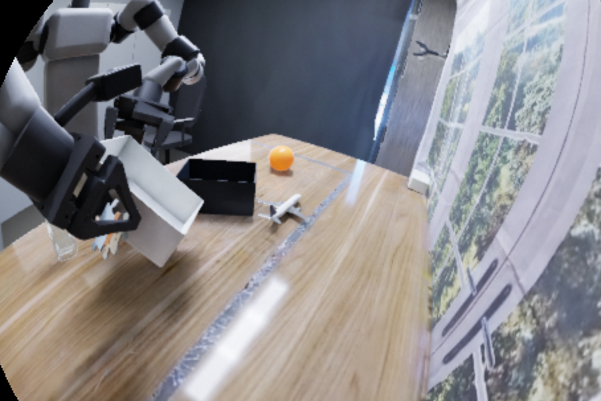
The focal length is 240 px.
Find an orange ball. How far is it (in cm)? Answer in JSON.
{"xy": [277, 156], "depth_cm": 65.7}
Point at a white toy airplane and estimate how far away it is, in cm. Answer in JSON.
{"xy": [272, 216], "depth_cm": 44.9}
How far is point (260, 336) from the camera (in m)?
0.265
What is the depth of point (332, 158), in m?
0.941
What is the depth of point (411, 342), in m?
0.302
